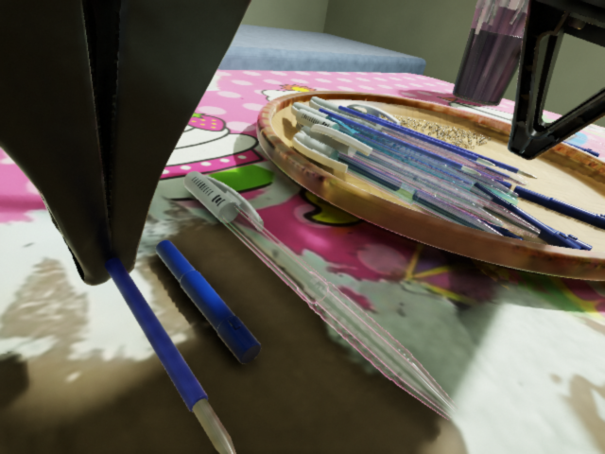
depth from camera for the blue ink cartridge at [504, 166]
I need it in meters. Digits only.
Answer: 0.217
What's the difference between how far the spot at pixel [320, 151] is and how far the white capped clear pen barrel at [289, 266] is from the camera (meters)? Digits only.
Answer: 0.100
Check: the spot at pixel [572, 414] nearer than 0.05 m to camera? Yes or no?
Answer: no
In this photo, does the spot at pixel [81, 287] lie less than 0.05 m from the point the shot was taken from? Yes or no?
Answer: no
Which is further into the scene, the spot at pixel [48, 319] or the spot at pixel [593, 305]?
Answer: spot at pixel [593, 305]
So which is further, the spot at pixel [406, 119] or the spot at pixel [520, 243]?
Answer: spot at pixel [406, 119]
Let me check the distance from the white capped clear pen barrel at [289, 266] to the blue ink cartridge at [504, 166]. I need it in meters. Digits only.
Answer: 0.164
